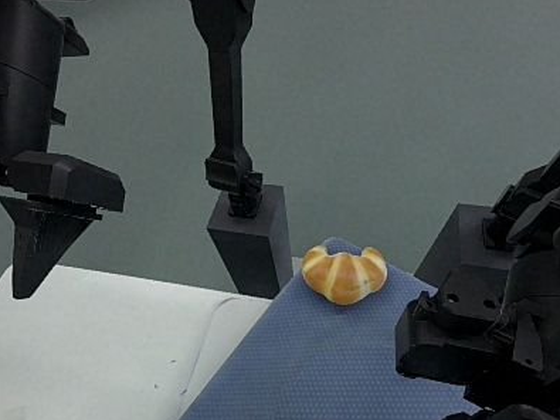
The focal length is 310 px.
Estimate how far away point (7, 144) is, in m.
0.212
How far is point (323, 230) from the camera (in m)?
1.446
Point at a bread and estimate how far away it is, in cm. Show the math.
Pixel: (363, 278)
Endpoints: (303, 274), (385, 276)
Size in pixels = sqrt((385 - 303)^2 + (276 - 274)^2) = 82 px
True size: about 9.4 cm
Distance from the camera = focal length * true size / size in pixels = 310 * 9.4 / 82 = 35.5 cm
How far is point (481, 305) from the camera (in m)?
0.163
